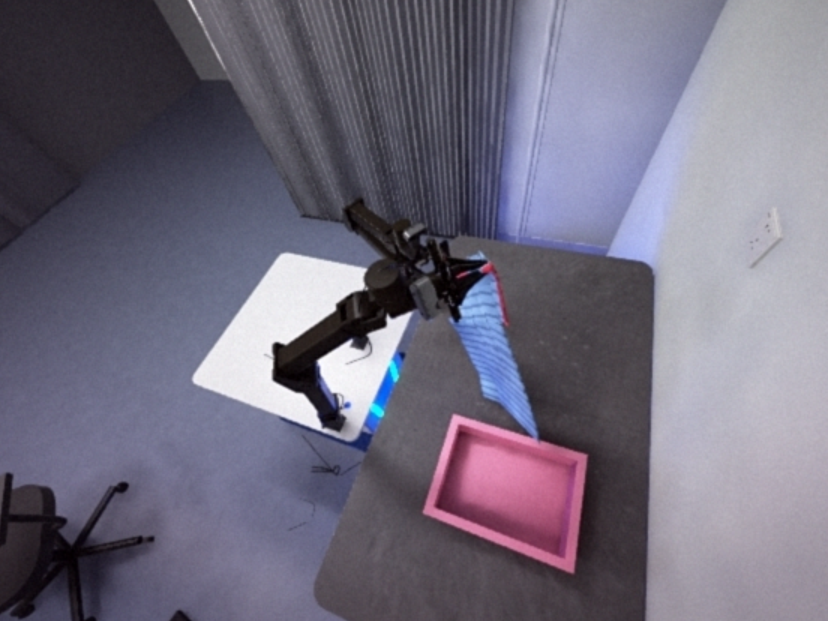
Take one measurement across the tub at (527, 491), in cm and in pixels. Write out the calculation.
Actual span ≈ 27.3 cm
Edge pixels: (498, 542), (530, 438)
Span in the image = √((530 - 498)² + (542 - 438)²) = 109 px
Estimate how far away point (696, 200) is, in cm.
104.3
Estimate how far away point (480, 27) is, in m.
1.426
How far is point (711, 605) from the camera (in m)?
0.591
